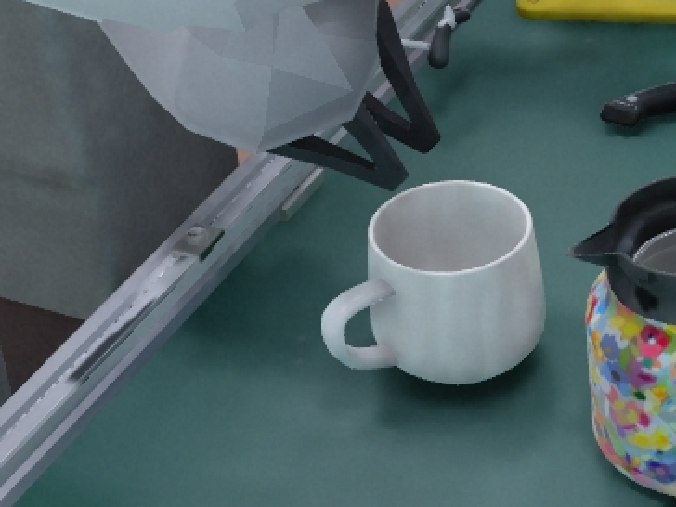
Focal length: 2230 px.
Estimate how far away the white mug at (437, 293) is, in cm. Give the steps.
Actual size ≈ 11.0 cm
Endpoints: (423, 378), (456, 180)
Size in the image = √((456 - 423)² + (378 - 180)²) = 201 px
Distance from the camera = focal length · actual size / size in the image = 2230 · 11.0 / 201 = 122.0 cm
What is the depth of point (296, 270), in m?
1.296
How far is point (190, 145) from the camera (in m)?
1.489
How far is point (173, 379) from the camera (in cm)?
122.3
